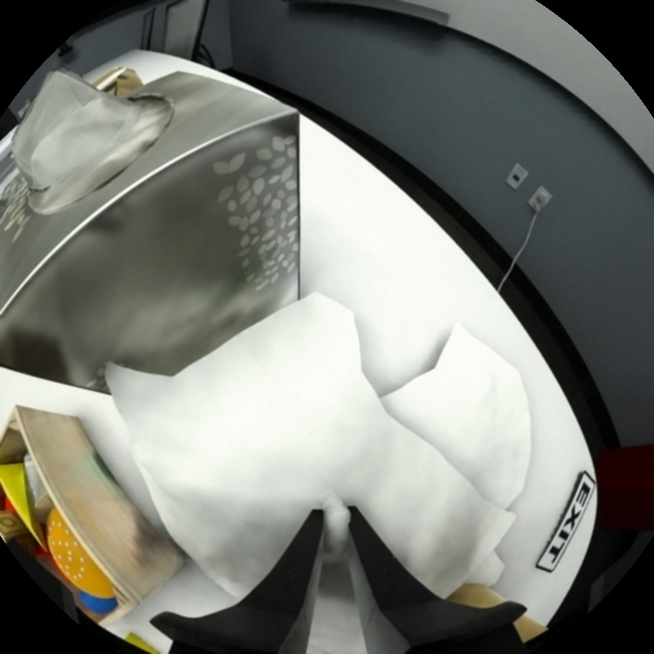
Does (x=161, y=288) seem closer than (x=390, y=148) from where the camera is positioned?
Yes

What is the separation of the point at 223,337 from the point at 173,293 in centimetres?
5.7

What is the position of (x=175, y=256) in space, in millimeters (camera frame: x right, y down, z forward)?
(-46, -21, 70)

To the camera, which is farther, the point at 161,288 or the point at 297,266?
the point at 297,266

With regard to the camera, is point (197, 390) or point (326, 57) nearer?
point (197, 390)

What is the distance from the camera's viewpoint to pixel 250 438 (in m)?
0.094

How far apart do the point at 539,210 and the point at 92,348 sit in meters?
1.253

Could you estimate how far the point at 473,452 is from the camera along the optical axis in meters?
0.127

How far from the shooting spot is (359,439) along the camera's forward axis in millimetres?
100

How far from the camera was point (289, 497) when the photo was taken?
9.0 centimetres

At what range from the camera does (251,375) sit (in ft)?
0.344

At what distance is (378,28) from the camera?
0.686 meters

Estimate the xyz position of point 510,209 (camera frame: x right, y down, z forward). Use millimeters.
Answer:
(790, -508, 883)

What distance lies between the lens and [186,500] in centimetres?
9.0

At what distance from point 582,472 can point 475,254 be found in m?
1.183

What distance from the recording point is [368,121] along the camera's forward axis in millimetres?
1214

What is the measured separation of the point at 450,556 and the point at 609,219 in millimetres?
1134
